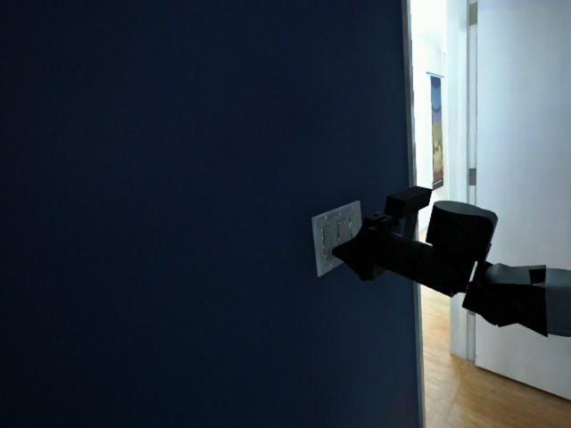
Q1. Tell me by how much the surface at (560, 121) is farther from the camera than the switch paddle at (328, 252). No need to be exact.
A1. Around 62 cm.

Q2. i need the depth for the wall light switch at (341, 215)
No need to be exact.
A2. Around 56 cm.

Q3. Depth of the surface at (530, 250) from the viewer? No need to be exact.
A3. Around 132 cm.

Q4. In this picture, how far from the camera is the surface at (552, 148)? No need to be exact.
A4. Around 119 cm.

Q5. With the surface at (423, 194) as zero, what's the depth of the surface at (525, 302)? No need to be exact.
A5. Around -9 cm.

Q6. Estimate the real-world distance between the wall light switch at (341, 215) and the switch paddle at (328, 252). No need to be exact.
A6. Around 8 cm.

